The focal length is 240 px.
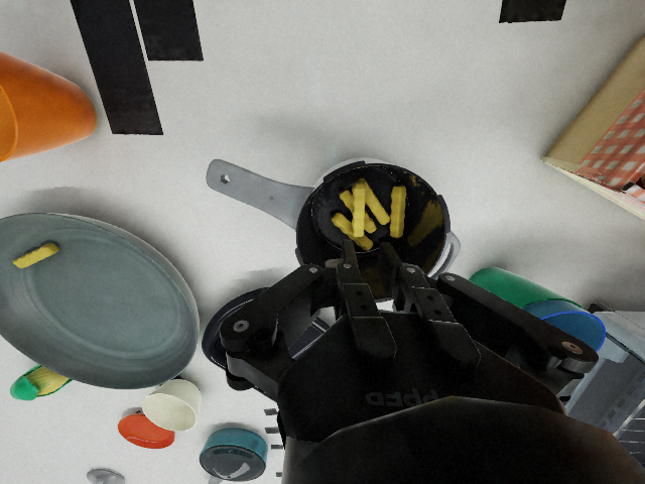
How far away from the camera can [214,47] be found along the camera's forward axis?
0.20 m

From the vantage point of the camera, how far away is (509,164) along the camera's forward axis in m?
0.23

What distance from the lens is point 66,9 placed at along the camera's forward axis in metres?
0.19

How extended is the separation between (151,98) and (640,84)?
383mm

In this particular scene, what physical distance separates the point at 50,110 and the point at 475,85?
0.34m

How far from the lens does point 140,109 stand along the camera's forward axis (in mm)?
222

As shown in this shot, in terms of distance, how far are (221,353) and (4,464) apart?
62.3 cm

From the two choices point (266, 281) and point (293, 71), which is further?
point (266, 281)

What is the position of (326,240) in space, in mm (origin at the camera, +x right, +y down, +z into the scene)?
(4, -2, 262)

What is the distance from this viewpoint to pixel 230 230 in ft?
0.88

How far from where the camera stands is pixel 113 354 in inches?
13.29

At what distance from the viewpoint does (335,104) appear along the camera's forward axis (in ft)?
0.71

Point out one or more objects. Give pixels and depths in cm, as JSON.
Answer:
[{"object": "cream bowl", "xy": [182, 397], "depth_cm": 33.2}, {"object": "yellow french fry", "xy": [20, 261], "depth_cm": 26.6}]

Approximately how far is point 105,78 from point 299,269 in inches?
10.18

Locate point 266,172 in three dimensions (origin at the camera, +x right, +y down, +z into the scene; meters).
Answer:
(-0.057, -0.070, 0.242)

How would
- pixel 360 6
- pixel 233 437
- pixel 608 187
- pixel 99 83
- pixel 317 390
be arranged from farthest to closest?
pixel 233 437
pixel 99 83
pixel 360 6
pixel 608 187
pixel 317 390

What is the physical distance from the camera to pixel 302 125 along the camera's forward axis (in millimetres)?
224

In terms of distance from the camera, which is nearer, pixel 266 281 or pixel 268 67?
pixel 268 67
